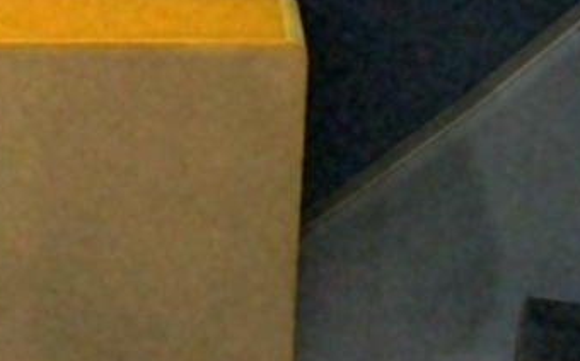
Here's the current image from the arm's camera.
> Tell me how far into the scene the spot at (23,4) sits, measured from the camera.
4.6 inches
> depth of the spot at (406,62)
5.1 inches
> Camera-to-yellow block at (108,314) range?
4.9 inches
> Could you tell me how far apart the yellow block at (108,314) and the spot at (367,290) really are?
1.0 inches
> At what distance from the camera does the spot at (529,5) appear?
5.0 inches
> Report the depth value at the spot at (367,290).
5.4 inches
